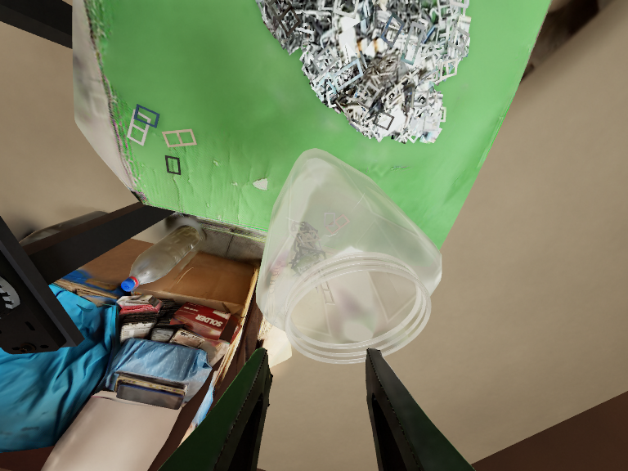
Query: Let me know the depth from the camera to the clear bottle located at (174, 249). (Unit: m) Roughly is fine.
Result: Approximately 0.64 meters.
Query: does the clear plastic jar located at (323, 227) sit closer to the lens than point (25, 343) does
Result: Yes.
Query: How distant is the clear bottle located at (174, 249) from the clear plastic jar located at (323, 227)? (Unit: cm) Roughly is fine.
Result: Approximately 68 centimeters.
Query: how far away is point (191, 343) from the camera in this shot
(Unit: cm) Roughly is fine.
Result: Approximately 59 centimeters.
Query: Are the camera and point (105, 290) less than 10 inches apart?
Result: No.
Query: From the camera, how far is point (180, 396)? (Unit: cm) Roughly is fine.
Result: Approximately 54 centimeters.
